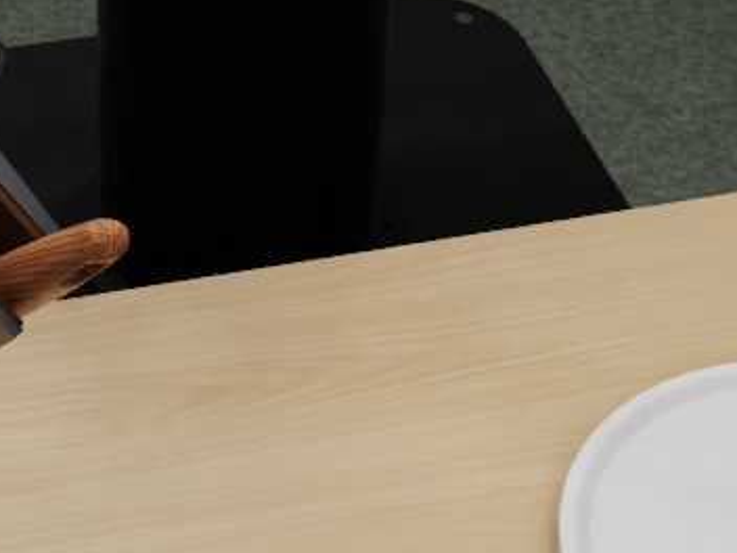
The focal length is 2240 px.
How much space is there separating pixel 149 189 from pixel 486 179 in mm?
257

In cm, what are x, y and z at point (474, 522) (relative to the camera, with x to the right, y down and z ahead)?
(4.1, 9.5, 86.4)

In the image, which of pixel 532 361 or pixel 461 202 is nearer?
pixel 532 361

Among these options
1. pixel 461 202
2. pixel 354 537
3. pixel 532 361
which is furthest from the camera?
pixel 461 202

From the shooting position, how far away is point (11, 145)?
1.368 m

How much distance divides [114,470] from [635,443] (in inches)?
8.11

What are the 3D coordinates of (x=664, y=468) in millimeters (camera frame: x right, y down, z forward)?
(116, 75, 880)

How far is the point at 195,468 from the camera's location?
0.875 metres

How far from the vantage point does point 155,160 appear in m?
1.187

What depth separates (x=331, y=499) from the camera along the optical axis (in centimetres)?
86.7

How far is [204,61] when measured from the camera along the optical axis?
3.714 ft

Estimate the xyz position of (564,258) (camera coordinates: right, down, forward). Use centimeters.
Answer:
(8.6, -0.8, 98.5)

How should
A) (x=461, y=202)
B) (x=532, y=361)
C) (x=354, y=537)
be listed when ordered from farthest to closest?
(x=461, y=202) > (x=532, y=361) > (x=354, y=537)

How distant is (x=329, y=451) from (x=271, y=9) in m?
0.303

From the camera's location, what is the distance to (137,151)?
1.194 metres

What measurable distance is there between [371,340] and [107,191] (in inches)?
13.70

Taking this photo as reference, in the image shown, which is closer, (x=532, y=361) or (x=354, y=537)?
(x=354, y=537)

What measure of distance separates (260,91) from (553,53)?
101.4 centimetres

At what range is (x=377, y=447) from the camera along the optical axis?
35.06 inches

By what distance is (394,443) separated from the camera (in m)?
0.893

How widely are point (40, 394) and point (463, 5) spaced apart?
26.99 inches

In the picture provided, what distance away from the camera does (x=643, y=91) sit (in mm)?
2088
